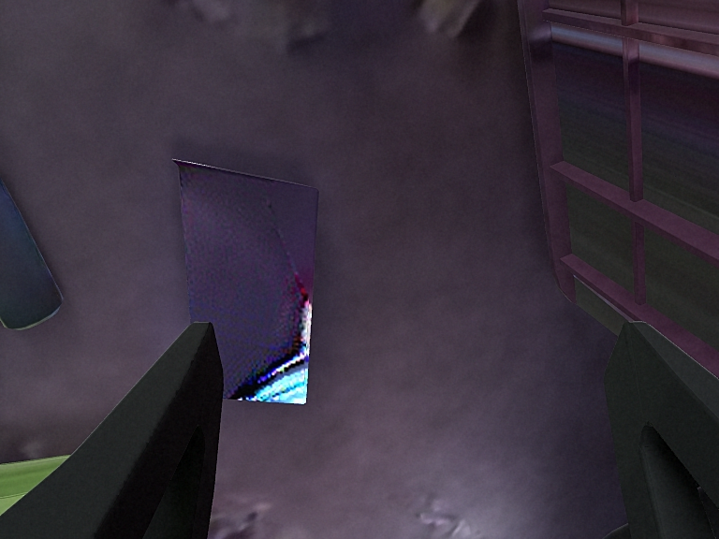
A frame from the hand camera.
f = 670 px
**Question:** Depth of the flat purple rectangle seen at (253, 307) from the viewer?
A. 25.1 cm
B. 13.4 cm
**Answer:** A.

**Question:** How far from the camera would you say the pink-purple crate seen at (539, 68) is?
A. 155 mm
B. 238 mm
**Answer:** B.

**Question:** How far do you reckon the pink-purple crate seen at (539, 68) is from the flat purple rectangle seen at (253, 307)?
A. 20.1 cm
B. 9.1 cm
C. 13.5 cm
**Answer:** C.

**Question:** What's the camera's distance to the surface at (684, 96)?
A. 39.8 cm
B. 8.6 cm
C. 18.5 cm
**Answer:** C.

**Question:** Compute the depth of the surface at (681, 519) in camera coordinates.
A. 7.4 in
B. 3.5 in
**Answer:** B.

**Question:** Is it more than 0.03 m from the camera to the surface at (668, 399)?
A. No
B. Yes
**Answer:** B.

